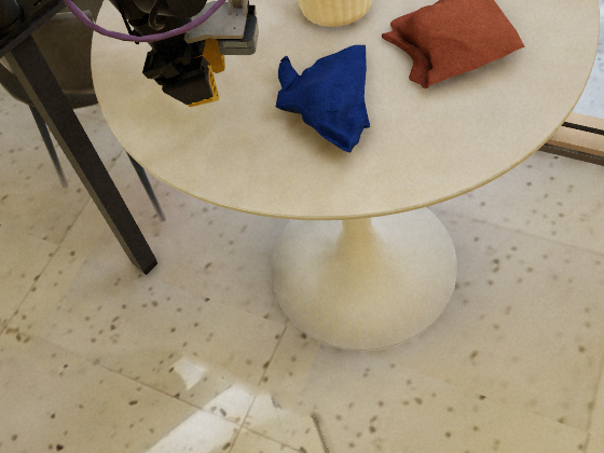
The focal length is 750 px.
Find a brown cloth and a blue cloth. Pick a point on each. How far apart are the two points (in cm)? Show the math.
Brown cloth: pixel (474, 35), depth ≈ 93.4 cm
Blue cloth: pixel (331, 91), depth ≈ 90.6 cm
Gap in the image plane ≈ 19.4 cm
Depth gap = 93.4 − 90.6 = 2.8 cm
Distance = √(gap in the image plane² + depth gap²) = √(19.4² + 2.8²) = 19.6 cm
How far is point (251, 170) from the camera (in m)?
0.92
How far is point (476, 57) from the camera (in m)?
0.93
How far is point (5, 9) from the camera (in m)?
1.10
